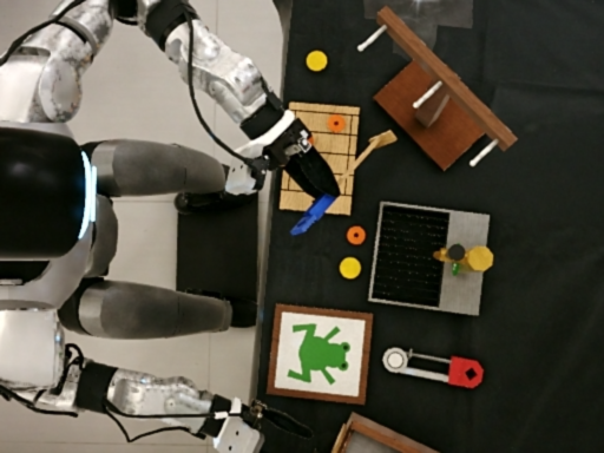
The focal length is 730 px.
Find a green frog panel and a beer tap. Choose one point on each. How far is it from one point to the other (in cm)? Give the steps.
Green frog panel: pixel (301, 342), depth ≈ 104.9 cm
Beer tap: pixel (454, 286), depth ≈ 102.8 cm
Difference across the image ≈ 23.3 cm
Depth difference = 104.9 - 102.8 = 2.1 cm
Straight-line distance = √(difference across the image² + depth difference²) = √(23.3² + 2.1²) = 23.4 cm
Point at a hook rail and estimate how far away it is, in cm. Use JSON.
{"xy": [446, 129], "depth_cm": 105.8}
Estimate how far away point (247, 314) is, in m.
1.786
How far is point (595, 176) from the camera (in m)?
1.058
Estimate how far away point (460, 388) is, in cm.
104.0
